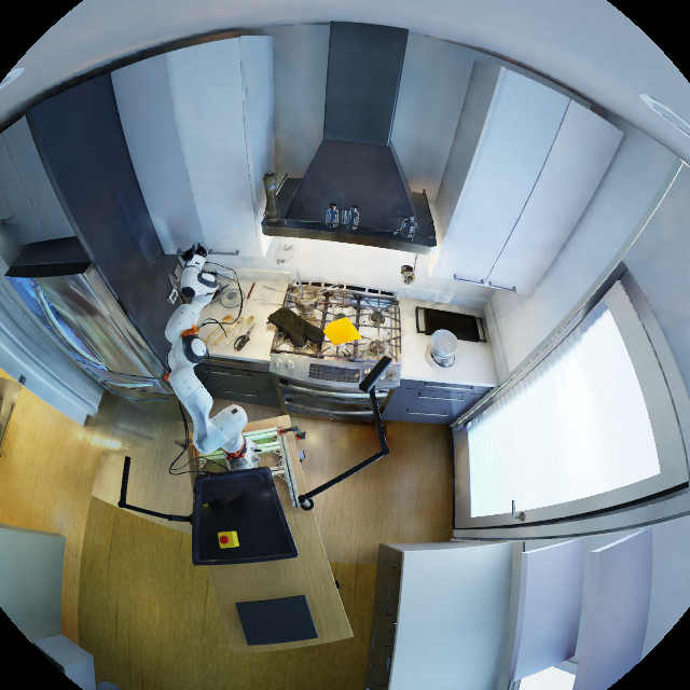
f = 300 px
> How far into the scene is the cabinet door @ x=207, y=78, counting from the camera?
0.695 m
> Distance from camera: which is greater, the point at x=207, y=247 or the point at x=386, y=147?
the point at x=207, y=247
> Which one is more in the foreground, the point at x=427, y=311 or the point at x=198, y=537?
the point at x=198, y=537
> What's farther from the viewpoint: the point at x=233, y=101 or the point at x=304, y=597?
the point at x=304, y=597
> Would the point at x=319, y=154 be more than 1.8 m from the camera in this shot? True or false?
false
